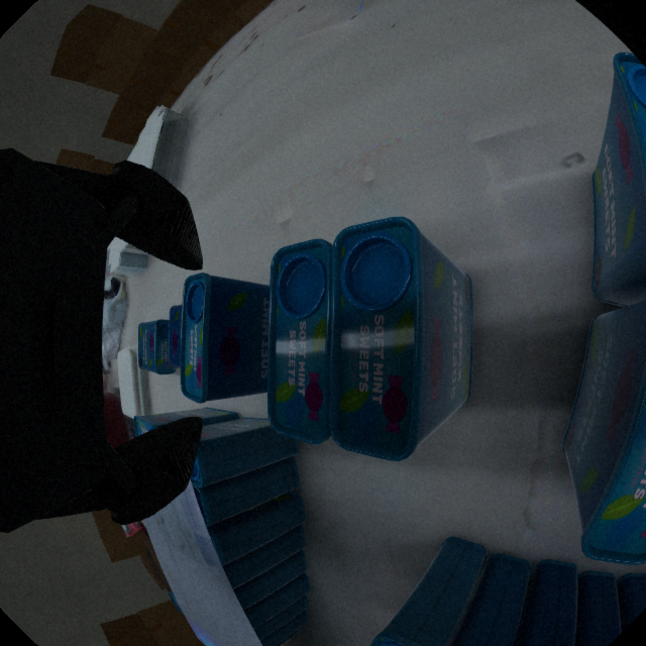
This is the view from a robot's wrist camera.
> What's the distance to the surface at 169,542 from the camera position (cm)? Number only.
21.5
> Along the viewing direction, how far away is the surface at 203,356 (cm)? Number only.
17.1
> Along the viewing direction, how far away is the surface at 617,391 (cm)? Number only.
6.5
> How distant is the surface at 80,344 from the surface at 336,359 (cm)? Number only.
8.5
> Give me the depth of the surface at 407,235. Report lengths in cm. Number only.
9.5
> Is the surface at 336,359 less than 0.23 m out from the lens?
yep
